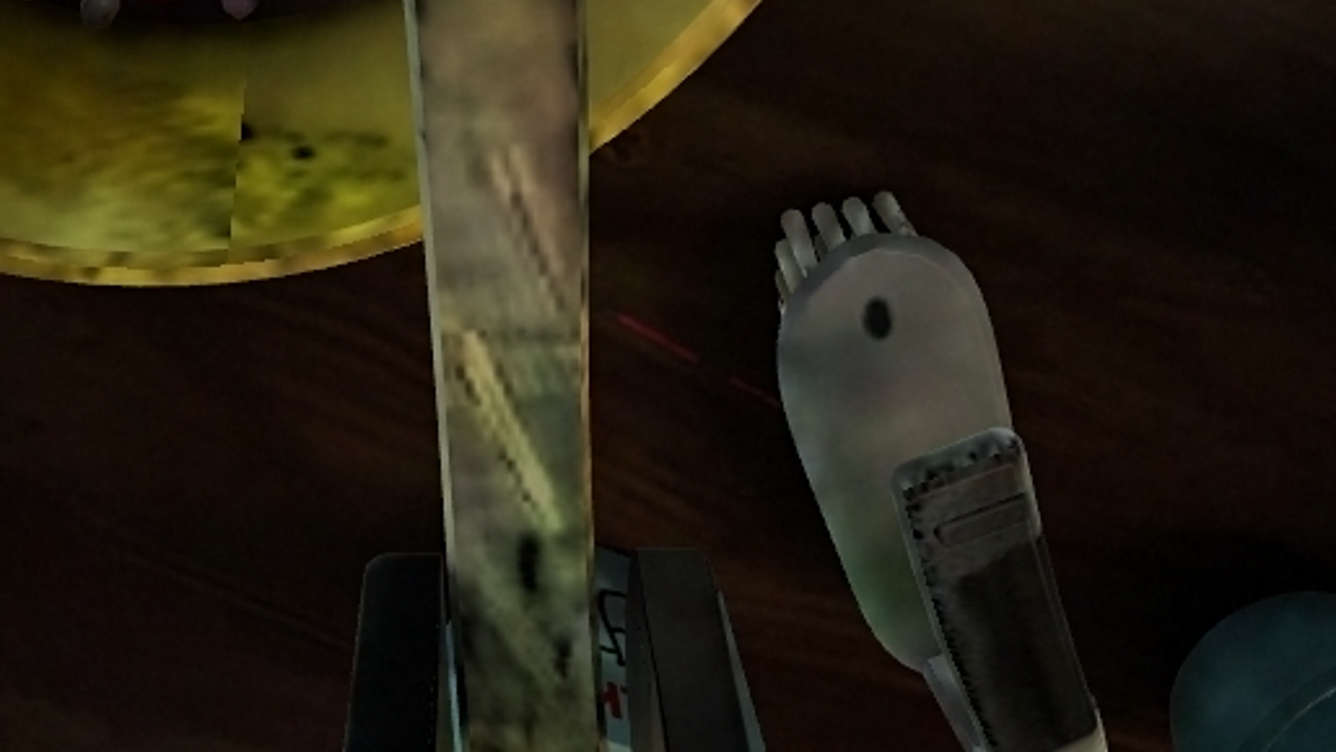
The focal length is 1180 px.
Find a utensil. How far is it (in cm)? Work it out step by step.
Position in the image: (504, 457)
Endpoints: (428, 287), (588, 282)
Apparent size = √((588 − 428)² + (287 − 282)²) = 160 px
Real size ≈ 1.2 cm
Depth = focal length × real size / apparent size = 1180 × 1.2 / 160 = 8.8 cm
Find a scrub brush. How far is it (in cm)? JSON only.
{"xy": [914, 330], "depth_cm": 19.5}
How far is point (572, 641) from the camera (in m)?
0.103
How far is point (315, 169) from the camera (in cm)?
15.0
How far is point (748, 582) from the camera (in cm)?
25.6
